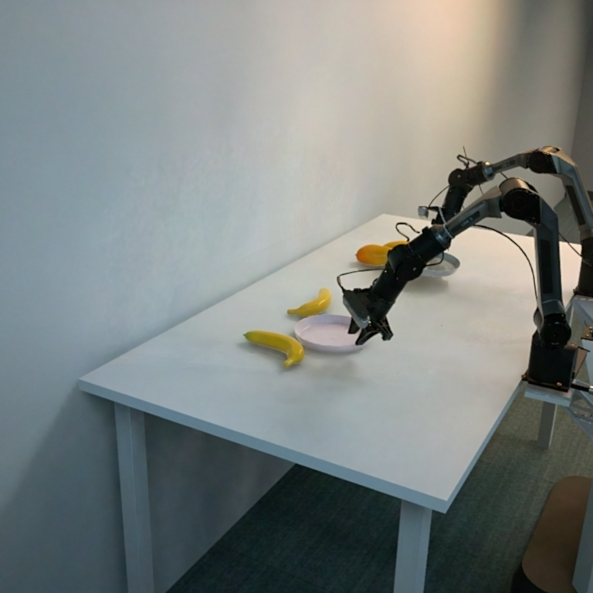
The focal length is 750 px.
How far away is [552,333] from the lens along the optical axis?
150.1 cm

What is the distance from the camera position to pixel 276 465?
2456mm

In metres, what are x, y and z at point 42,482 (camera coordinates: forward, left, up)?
(1.511, 0.514, -0.376)

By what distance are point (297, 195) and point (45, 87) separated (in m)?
1.007

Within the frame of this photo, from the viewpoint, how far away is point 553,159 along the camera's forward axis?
198.1 cm

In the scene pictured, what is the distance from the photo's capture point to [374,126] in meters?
2.618

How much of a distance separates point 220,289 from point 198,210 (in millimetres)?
247

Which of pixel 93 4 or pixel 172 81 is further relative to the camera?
pixel 172 81

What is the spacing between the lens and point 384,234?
258.9 centimetres

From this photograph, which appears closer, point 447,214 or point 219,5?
point 219,5

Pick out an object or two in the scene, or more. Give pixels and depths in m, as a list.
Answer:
- yellow banana [271, 338]: 1.679 m

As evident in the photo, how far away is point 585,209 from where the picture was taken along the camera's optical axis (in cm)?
199.6

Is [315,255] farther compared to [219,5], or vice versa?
[315,255]

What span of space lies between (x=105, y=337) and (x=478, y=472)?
1.512 meters

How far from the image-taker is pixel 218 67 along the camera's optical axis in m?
1.753

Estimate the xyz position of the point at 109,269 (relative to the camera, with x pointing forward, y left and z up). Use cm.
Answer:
(156.1, 39.2, 5.6)

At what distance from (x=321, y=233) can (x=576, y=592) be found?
1.255m

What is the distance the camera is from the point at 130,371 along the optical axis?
5.171ft
